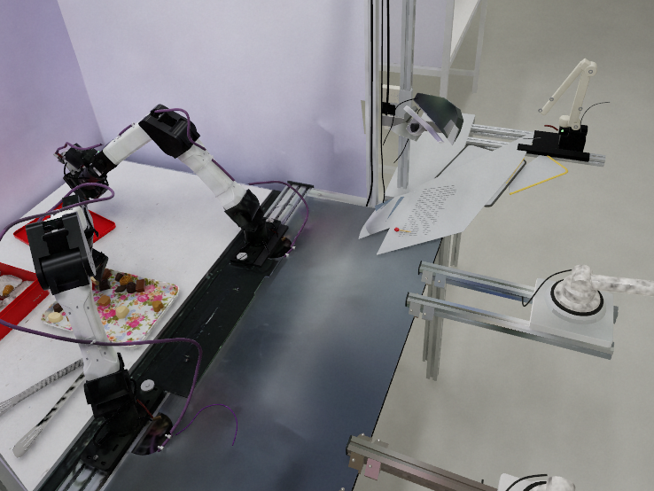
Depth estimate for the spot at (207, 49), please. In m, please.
1.67
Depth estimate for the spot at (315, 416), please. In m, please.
1.23
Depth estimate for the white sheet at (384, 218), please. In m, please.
1.70
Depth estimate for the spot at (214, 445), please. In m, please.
1.20
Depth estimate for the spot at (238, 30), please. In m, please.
1.59
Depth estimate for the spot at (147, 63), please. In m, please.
1.79
